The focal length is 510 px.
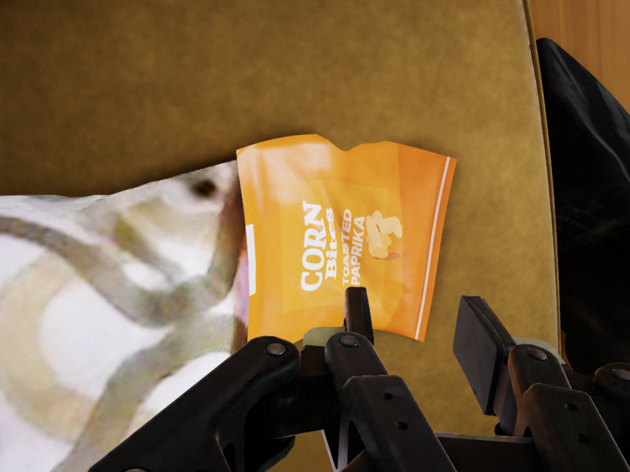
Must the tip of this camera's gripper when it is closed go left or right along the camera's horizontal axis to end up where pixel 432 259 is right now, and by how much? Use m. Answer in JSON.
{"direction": "right", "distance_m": 0.045}

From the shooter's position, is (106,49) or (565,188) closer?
(106,49)

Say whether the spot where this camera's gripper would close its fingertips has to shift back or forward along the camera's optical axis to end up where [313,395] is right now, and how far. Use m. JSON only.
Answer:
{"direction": "back", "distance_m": 0.052}

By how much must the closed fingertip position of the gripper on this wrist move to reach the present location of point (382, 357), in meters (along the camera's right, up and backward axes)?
(0.016, -0.058, -0.184)

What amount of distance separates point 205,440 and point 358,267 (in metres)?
0.24

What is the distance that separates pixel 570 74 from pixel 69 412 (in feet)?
2.14

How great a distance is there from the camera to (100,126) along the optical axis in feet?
0.98

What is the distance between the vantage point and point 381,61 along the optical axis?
295 millimetres

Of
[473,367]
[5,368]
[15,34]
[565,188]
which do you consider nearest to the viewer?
[473,367]

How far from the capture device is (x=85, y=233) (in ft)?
0.87

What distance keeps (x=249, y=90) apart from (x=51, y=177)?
0.13 metres

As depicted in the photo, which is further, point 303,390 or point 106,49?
point 106,49

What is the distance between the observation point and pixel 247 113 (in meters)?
0.30

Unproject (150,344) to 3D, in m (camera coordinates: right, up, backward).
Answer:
(-0.080, -0.053, -0.248)

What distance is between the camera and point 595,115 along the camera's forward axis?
574mm

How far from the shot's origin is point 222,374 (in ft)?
0.35

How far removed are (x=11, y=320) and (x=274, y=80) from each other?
18.1cm

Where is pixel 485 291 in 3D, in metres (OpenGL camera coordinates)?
(0.119, -0.038, -0.353)

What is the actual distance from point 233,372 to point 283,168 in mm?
188

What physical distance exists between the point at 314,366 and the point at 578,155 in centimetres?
48.0

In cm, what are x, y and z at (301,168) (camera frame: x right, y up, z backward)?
(-0.8, 3.9, -29.3)

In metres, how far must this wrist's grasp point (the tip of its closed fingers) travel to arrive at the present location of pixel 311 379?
0.06

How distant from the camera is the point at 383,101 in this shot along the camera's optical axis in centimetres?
30.1

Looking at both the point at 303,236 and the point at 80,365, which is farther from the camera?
the point at 303,236

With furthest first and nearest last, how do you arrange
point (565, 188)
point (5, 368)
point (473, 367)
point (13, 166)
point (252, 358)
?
point (565, 188)
point (13, 166)
point (5, 368)
point (473, 367)
point (252, 358)

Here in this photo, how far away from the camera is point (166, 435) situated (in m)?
0.09

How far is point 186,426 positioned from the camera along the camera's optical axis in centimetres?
9.1
